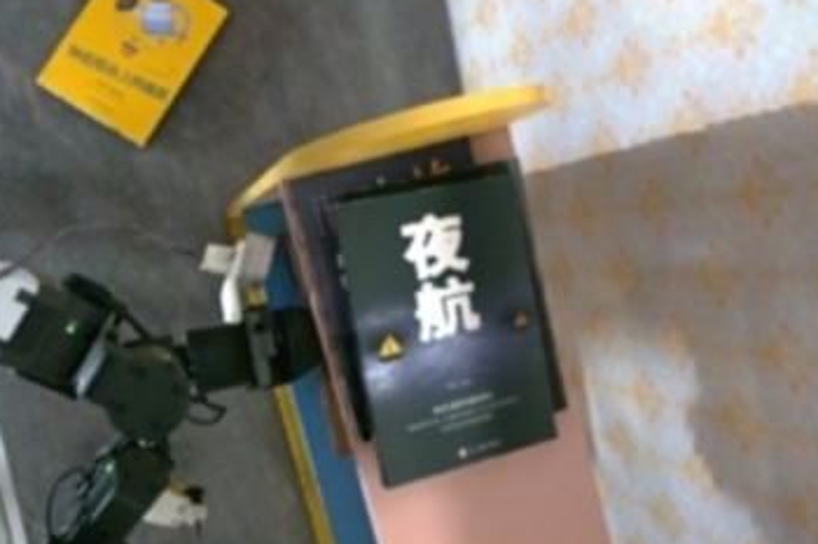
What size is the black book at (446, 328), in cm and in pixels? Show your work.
Actual span ≈ 21.0 cm
Edge pixels: (419, 189), (473, 464)
Span in the image = √((473 - 419)² + (464 - 189)²) = 280 px
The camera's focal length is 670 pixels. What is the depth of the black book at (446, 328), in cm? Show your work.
Distance = focal length · actual span / span in the image = 670 · 21.0 / 280 = 50.2 cm
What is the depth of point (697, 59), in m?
0.590
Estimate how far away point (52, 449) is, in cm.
83.7
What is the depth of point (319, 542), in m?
0.934
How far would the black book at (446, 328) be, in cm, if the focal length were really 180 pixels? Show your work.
Distance = focal length · actual span / span in the image = 180 · 21.0 / 280 = 13.5 cm
